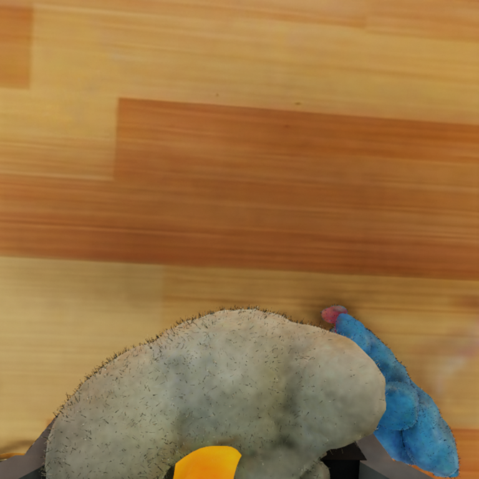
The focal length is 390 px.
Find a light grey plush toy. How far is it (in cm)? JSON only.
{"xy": [204, 370], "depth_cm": 6.0}
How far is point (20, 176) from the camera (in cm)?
14.1
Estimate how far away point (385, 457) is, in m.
0.069
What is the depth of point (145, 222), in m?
0.145
